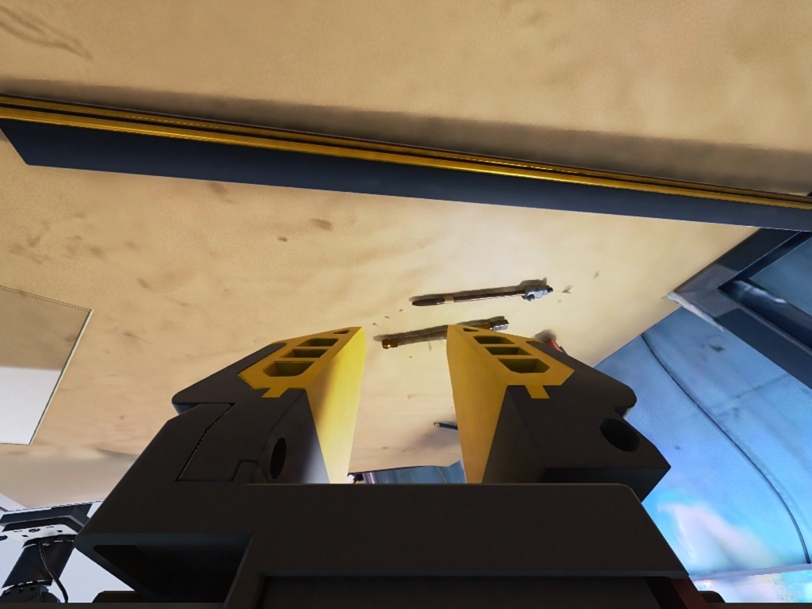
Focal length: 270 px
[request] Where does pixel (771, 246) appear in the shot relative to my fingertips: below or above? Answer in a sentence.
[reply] In the shot, pixel (771, 246) is above the fingertips.
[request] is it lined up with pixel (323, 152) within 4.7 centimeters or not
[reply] no
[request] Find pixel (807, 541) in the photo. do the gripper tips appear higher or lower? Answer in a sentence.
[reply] In the photo, the gripper tips appear higher than pixel (807, 541).
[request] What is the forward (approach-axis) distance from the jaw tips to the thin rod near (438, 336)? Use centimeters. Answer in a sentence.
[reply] The along-axis distance from the fingertips to the thin rod near (438, 336) works out to 14.5 centimeters.
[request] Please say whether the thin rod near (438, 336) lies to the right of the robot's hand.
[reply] yes
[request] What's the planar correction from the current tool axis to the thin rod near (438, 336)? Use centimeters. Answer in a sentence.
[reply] In the gripper's frame, pointing the fingers straight at the thin rod near (438, 336) calls for a shift of 3.5 centimeters to the right and 10.4 centimeters down.
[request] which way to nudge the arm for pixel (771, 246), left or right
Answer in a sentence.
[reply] Measured against the claw, pixel (771, 246) lies right.
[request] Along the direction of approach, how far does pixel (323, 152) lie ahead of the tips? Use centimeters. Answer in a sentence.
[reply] In the pointing direction, the distance still to close between the jaws and pixel (323, 152) is 7.0 centimeters.
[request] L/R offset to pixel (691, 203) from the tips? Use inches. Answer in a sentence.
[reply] Measured left/right from the fingertips, pixel (691, 203) sits 8.7 inches to the right.
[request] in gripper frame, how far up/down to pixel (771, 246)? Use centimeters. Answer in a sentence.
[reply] The TCP, moving up or down in the end effector's frame to center on pixel (771, 246), needs to go 1.5 centimeters down.
